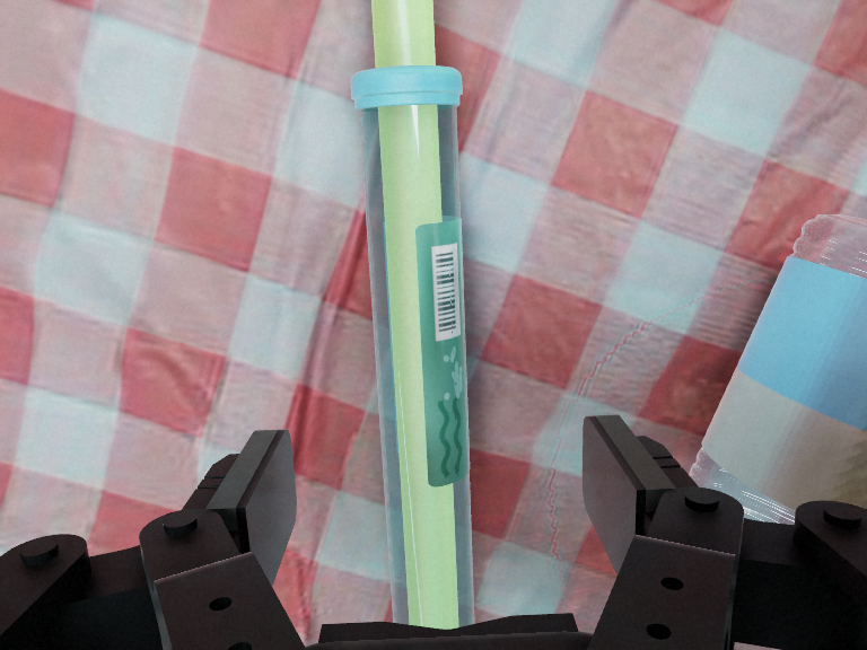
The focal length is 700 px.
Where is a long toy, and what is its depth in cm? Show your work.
Pixel: (413, 422)
Opposite edges: (372, 315), (465, 313)
Size in the image = sqrt((465 - 372)^2 + (315 - 313)^2) = 93 px
Real size ≈ 2.8 cm
Distance from the camera = focal length * real size / size in the image = 700 * 2.8 / 93 = 21.1 cm
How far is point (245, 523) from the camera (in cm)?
11.5
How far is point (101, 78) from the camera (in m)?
0.22
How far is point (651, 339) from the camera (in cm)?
24.0
